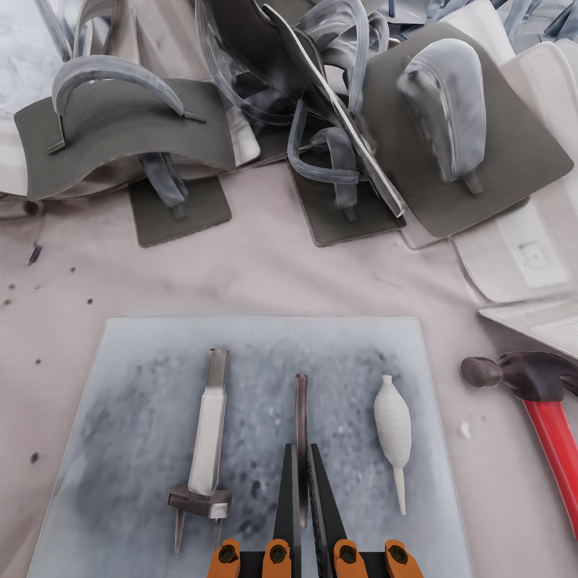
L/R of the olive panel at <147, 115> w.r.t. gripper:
Left
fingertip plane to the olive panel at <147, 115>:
0.050 meters
